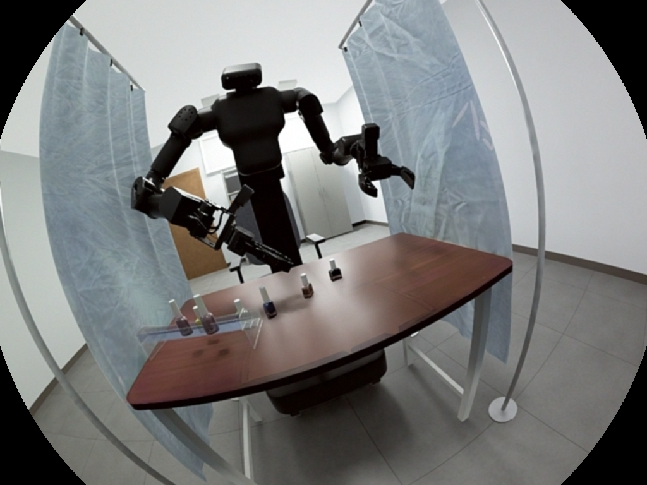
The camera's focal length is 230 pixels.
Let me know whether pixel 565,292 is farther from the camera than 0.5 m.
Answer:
Yes
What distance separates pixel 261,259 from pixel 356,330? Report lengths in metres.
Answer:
0.272 m
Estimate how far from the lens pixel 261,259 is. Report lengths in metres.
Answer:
0.543 m
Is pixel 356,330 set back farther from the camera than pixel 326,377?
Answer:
No
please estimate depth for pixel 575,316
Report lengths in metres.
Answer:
0.802 m
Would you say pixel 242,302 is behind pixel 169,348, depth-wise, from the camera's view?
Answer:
Yes
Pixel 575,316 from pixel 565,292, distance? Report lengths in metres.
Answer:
0.308 m
